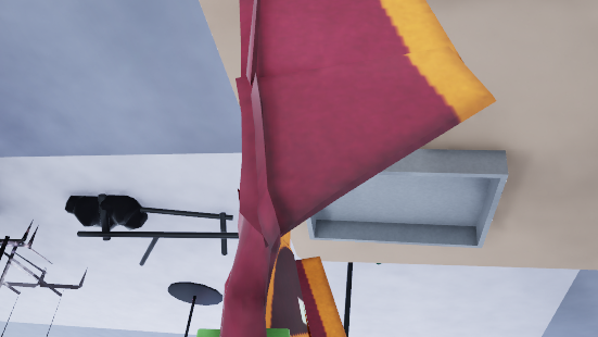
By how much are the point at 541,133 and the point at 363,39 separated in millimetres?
595

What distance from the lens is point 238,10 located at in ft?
1.92

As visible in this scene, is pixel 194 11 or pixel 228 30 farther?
pixel 194 11

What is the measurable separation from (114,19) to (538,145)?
4.953 ft

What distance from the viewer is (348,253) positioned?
40.67 inches

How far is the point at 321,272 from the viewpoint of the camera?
0.44 m

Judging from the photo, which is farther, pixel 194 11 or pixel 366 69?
pixel 194 11

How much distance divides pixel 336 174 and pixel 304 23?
0.06 meters

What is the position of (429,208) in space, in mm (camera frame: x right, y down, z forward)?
(203, 62, 861)

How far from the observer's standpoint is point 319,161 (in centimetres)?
14.7

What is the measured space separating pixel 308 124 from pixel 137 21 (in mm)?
1807

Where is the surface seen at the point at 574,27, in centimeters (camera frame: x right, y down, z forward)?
(27.6, -14.1, 56.3)

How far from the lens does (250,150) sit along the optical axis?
0.15m

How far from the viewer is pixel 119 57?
6.421 feet

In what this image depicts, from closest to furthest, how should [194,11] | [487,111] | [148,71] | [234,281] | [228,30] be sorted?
[234,281] < [228,30] < [487,111] < [194,11] < [148,71]

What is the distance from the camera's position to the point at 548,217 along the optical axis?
85.5 cm

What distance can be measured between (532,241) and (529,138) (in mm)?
282

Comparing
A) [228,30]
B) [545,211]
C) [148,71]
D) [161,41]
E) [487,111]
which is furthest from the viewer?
[148,71]

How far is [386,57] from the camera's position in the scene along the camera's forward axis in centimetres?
17.0

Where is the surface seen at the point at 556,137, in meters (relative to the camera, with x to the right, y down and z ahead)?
(0.322, -0.039, 0.701)

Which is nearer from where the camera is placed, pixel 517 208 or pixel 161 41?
pixel 517 208

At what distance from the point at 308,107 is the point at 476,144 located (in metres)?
0.61

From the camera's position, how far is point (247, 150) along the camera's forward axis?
150 millimetres
